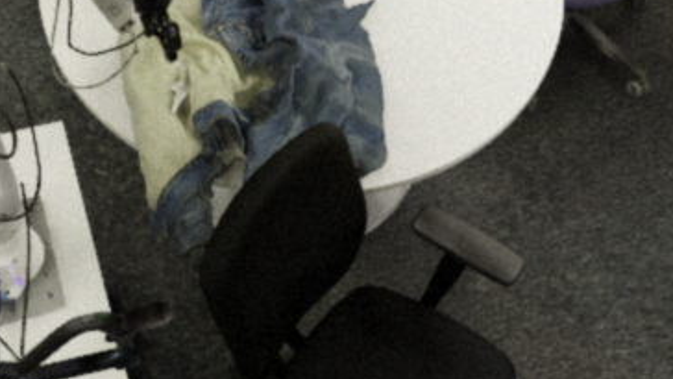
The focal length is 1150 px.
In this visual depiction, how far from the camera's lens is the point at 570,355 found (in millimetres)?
3010

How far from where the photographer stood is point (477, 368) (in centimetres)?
246.5

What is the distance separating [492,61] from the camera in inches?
100.81

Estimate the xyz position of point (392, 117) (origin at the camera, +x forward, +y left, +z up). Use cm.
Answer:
(246.6, -12.0, 15.3)

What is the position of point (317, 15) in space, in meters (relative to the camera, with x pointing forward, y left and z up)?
(2.487, 0.042, 0.373)

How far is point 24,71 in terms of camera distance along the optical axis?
335.4 centimetres

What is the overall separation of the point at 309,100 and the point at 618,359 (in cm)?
120.4

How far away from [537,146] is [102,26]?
1.375m

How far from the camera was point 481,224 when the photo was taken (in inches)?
125.72

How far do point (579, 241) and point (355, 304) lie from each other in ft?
2.970

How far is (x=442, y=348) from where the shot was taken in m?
2.478

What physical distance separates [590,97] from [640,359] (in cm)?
83.6

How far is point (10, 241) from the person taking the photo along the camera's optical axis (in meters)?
2.033

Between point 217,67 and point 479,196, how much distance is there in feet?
3.607

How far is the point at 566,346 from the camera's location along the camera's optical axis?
3.023 meters

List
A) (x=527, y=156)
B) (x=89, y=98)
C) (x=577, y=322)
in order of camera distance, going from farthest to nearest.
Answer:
(x=527, y=156), (x=577, y=322), (x=89, y=98)

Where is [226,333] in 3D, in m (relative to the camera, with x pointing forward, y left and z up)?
(2.091, 0.200, -0.262)

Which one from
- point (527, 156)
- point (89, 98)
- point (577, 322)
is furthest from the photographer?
point (527, 156)

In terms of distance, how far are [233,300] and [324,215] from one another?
290 millimetres

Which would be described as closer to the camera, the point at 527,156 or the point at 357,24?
the point at 357,24

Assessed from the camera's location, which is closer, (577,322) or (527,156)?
(577,322)

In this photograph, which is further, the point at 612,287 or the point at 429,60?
the point at 612,287

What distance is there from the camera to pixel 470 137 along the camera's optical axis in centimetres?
245.3
